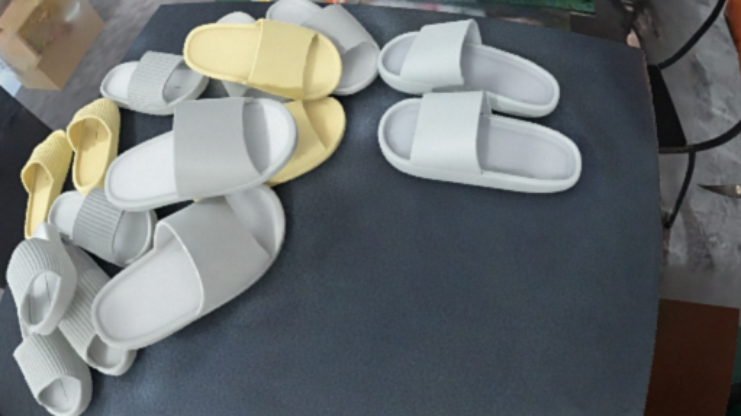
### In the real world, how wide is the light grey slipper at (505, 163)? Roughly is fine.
~4 inches

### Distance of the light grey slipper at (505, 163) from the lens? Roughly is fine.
~18 inches

